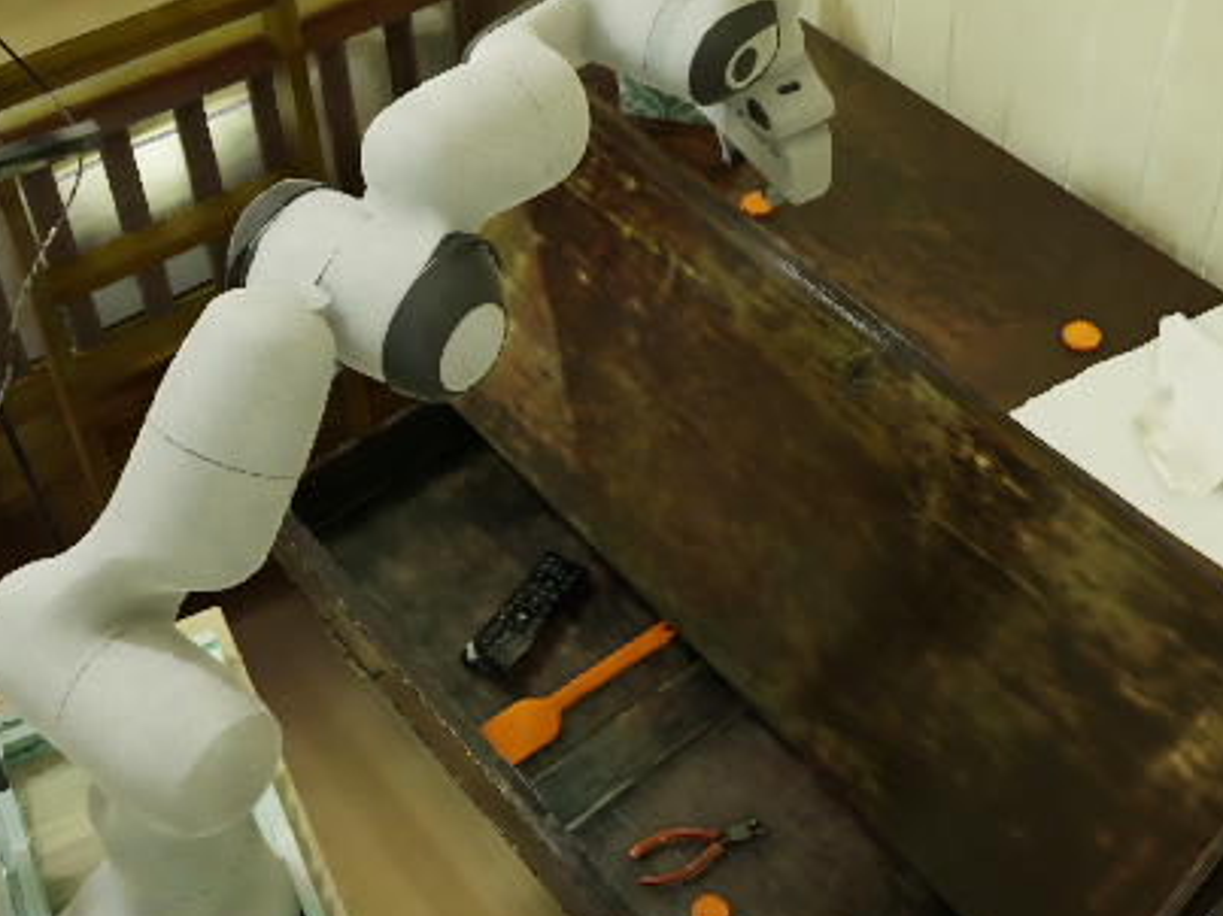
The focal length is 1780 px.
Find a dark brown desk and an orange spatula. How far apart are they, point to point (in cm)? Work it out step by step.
Dark brown desk: at (1066, 774), depth ≈ 142.3 cm
Orange spatula: at (520, 729), depth ≈ 172.7 cm
Difference in the image plane ≈ 46.1 cm
Depth difference = 172.7 − 142.3 = 30.4 cm
Total distance = √(difference in the image plane² + depth difference²) = √(46.1² + 30.4²) = 55.2 cm
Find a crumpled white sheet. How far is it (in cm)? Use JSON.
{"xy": [1188, 435], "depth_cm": 149.6}
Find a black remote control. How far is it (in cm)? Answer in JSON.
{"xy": [526, 632], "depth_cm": 178.9}
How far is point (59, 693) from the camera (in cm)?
119.3
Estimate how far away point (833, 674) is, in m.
1.56
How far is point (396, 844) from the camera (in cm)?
240.4
